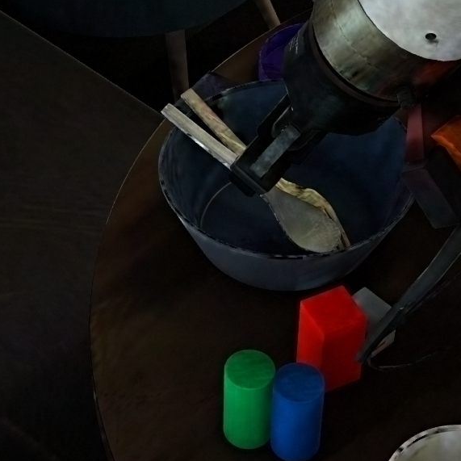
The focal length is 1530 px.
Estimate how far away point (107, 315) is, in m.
1.007
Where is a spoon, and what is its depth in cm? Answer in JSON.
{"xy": [301, 225], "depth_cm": 102.0}
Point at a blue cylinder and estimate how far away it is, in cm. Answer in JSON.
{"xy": [299, 411], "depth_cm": 88.3}
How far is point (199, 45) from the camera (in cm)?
289.6
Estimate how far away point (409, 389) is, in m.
0.958
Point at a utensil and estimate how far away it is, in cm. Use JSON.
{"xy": [203, 115], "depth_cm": 105.4}
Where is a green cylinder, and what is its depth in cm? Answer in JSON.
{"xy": [245, 391], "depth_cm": 88.8}
